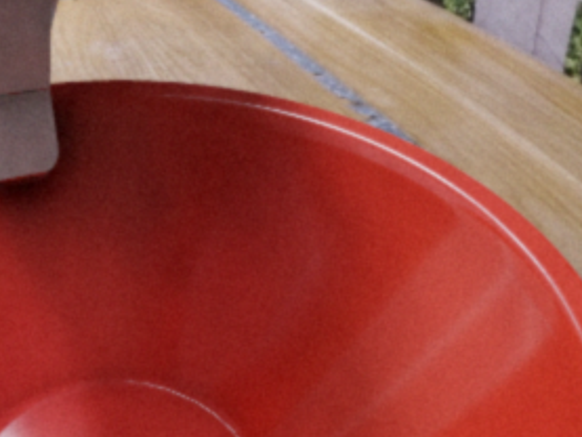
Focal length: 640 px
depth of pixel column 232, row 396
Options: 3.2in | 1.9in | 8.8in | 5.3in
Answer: 5.3in
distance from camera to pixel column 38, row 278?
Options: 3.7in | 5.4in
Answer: 5.4in
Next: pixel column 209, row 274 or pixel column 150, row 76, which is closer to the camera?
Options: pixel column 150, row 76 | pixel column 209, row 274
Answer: pixel column 209, row 274
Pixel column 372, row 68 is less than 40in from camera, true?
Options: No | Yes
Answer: Yes
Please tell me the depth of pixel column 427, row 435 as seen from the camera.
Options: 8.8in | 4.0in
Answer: 4.0in
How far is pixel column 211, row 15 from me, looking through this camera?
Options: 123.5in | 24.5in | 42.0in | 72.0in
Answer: 24.5in
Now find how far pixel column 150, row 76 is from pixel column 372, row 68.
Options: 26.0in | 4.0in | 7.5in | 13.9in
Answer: 7.5in
